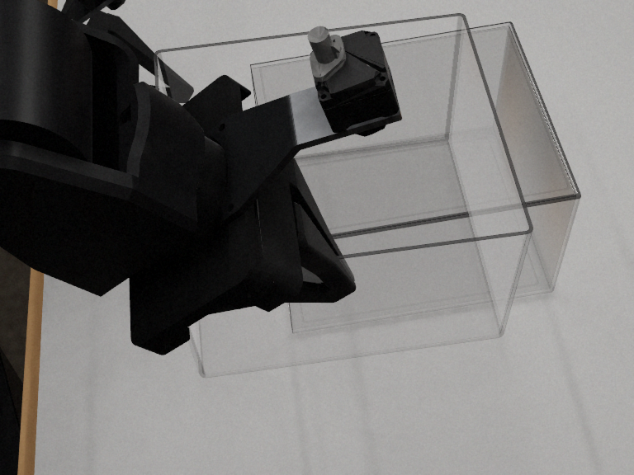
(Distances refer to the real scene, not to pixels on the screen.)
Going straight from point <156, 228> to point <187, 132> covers 1.5 inches.
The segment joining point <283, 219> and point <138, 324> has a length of 2.7 inches.
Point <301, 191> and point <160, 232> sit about 3.2 inches from each other.
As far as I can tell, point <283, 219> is 15.3 inches from the camera.
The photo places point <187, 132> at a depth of 14.1 inches.
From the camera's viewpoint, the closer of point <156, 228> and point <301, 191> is point <156, 228>.
